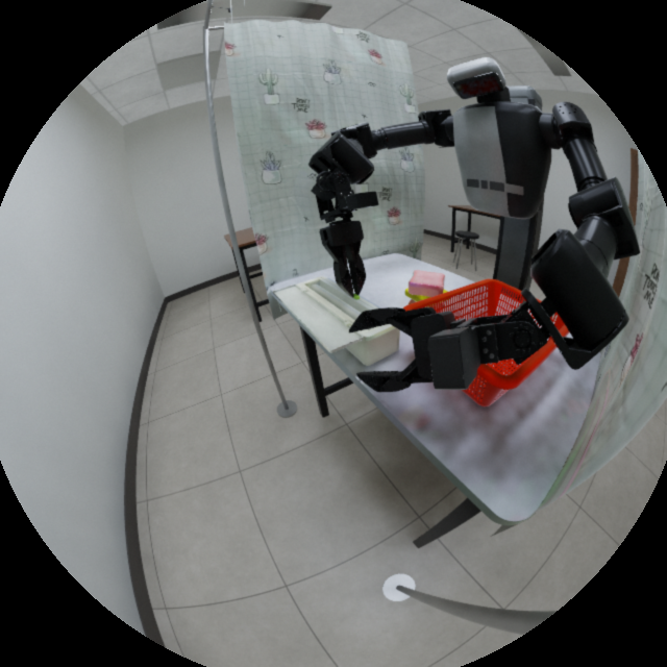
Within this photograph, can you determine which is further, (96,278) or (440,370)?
(96,278)

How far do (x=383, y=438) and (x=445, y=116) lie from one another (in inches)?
53.83

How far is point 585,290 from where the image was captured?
14.6 cm

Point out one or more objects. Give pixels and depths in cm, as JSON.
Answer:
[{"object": "white wrap dispenser", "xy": [328, 322], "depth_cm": 50.2}, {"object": "pink block", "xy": [427, 279], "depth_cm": 57.4}]

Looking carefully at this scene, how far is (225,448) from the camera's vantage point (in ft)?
3.701

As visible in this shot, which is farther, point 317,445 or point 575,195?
point 317,445

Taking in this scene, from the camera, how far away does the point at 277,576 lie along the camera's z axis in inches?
23.39

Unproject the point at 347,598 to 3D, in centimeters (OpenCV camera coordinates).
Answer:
(5.1, 95.6, 51.1)

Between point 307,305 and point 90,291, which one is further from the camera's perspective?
point 90,291

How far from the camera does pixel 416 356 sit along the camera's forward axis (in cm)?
30.0

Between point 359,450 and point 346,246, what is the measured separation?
936 millimetres

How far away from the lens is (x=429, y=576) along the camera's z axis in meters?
0.536

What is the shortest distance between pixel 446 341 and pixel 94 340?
1804mm

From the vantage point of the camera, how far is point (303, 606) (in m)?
0.489

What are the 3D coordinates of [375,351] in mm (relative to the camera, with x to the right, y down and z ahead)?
(82, 35, 470)

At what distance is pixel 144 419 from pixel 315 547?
55.27 inches

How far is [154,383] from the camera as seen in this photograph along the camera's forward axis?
1607mm

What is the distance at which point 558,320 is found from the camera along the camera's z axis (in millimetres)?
380
